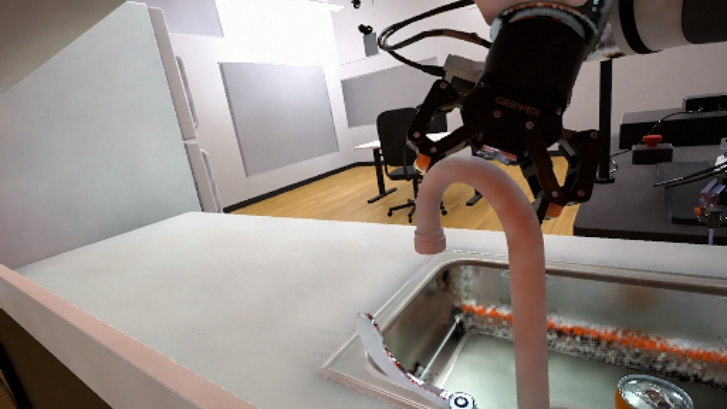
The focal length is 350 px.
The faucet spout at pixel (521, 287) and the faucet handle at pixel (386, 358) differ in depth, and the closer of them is the faucet spout.
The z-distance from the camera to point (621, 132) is 48.6 inches.
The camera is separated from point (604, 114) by 34.5 inches.
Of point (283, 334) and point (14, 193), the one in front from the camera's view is point (283, 334).
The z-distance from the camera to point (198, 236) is 41.6 inches.
